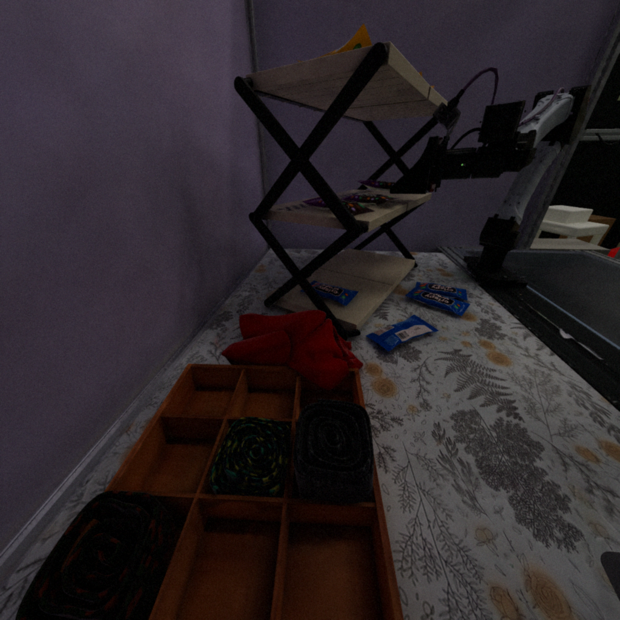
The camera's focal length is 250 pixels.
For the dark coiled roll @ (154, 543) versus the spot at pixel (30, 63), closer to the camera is the dark coiled roll @ (154, 543).
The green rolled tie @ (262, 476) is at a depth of 24.3 centimetres.
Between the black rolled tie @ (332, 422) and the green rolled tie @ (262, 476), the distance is 8.5 centimetres.
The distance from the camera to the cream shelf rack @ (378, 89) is 41.3 centimetres.
